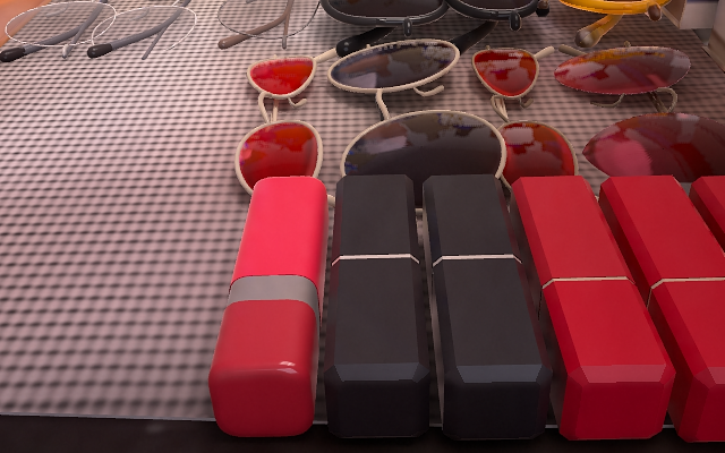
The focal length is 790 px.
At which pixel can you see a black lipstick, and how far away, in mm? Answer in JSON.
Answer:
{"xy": [512, 403], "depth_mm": 154}

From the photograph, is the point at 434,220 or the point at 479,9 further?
the point at 479,9

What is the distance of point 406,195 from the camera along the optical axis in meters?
0.205

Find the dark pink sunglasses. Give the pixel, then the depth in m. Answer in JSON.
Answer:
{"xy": [696, 154], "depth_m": 0.247}

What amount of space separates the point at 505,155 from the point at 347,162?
0.165 feet

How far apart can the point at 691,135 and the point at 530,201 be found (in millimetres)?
86

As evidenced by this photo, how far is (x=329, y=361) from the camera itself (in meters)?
0.155

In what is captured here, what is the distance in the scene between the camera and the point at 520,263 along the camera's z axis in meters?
0.181

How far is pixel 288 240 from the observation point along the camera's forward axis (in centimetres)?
19.0

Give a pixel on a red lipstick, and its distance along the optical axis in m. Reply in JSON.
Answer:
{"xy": [257, 325], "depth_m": 0.164}

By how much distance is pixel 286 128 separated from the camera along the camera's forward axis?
268mm

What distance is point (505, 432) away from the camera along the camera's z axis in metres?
0.159

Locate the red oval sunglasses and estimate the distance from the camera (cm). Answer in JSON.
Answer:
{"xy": [535, 144], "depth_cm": 25.2}

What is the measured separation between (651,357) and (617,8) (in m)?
0.223

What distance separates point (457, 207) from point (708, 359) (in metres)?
0.071

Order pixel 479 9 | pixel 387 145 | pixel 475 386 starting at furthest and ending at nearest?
1. pixel 479 9
2. pixel 387 145
3. pixel 475 386

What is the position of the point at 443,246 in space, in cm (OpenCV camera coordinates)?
(1.9, 0.5, 18.5)

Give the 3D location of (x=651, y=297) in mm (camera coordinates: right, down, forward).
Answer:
(63, 15, 172)

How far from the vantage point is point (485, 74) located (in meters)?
0.304

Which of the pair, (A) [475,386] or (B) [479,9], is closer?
(A) [475,386]

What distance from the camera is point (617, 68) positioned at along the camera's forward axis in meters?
0.299
